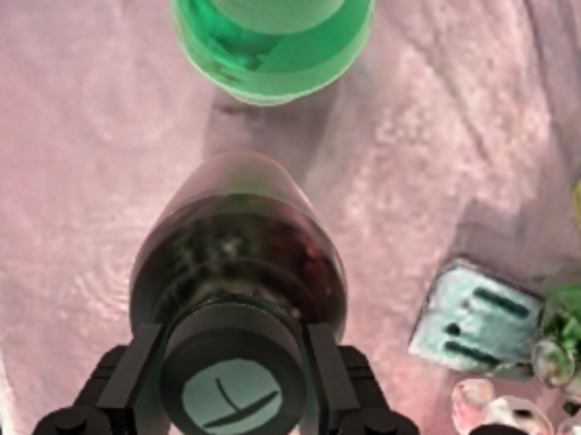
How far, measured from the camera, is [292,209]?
12.7 cm

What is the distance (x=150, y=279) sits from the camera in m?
0.111

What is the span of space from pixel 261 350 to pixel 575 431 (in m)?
0.271

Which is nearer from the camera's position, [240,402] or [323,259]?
[240,402]

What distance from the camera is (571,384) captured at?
0.268 meters

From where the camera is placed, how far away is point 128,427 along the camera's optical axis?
0.068m

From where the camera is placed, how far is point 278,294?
0.105m

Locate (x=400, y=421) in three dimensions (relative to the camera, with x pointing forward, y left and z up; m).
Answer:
(0.065, -0.017, -0.030)

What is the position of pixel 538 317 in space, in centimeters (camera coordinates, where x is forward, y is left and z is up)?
(28.7, -16.8, -6.1)

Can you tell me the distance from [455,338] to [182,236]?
22.9 cm

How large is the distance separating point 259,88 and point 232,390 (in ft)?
0.288

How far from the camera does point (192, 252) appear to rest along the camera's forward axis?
0.108 metres

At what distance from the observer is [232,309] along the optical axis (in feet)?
0.301

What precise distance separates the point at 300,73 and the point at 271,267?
0.055 meters

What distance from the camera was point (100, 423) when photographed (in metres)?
0.061
